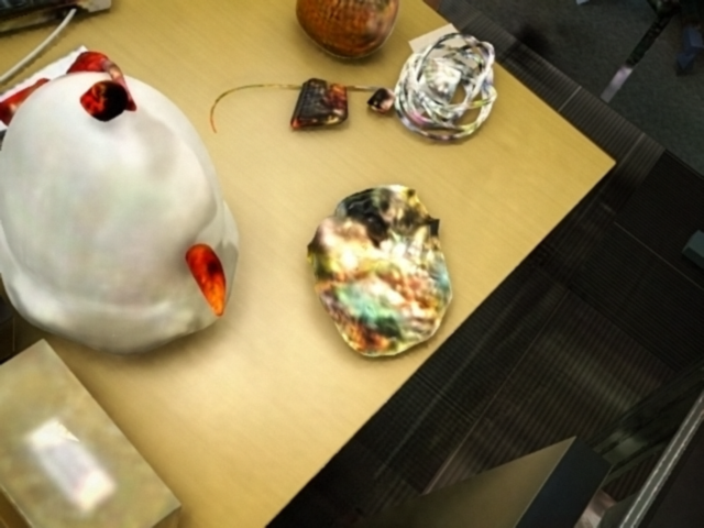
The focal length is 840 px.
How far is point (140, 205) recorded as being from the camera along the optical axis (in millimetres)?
564

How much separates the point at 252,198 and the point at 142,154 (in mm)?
250

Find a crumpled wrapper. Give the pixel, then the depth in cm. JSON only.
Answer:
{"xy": [378, 242], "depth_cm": 78.3}

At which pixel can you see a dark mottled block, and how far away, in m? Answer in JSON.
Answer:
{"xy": [321, 110], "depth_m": 0.866}

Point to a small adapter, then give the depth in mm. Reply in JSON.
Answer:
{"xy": [383, 101], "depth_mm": 893}

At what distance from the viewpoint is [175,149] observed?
0.579m

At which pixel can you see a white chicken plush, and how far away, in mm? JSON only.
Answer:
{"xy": [156, 266], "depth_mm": 604}

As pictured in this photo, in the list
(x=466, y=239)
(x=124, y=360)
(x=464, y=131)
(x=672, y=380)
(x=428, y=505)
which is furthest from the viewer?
(x=428, y=505)

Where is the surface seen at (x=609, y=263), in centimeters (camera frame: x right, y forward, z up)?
(59.1, 192.8, 0.1)

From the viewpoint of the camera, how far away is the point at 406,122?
89.5 cm

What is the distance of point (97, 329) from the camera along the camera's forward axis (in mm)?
630

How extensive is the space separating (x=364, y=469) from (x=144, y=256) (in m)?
0.996

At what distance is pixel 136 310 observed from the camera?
0.630 metres

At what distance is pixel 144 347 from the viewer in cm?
64.7

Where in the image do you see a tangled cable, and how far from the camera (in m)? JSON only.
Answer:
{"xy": [441, 90], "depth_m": 0.922}

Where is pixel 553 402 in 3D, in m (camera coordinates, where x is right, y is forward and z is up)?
(0.405, 1.686, -0.277)

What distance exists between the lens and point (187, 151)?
59.2 cm

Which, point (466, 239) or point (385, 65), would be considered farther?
point (385, 65)

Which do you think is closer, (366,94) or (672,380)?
(366,94)

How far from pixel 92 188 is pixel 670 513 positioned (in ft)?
1.661

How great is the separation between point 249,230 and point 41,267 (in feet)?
0.747

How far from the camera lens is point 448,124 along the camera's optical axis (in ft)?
3.006
